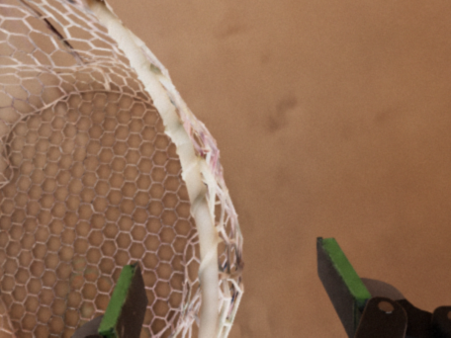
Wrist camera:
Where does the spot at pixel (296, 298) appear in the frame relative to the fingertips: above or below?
Below.
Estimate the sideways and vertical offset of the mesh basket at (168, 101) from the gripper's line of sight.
0.030 m to the left, then 0.078 m up.
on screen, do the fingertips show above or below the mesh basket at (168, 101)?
Below.
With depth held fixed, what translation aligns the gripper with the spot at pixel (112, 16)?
0.062 m to the left, then 0.121 m up.
